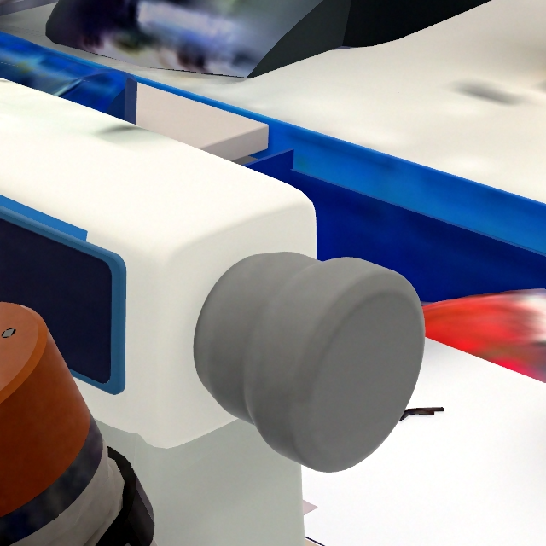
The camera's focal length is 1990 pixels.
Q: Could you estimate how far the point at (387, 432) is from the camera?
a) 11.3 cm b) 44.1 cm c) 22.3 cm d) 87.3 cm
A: d) 87.3 cm
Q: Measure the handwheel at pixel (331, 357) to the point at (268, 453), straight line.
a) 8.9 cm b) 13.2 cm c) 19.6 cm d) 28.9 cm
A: b) 13.2 cm
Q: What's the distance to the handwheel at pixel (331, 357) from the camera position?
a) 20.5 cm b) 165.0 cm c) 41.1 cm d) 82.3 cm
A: d) 82.3 cm
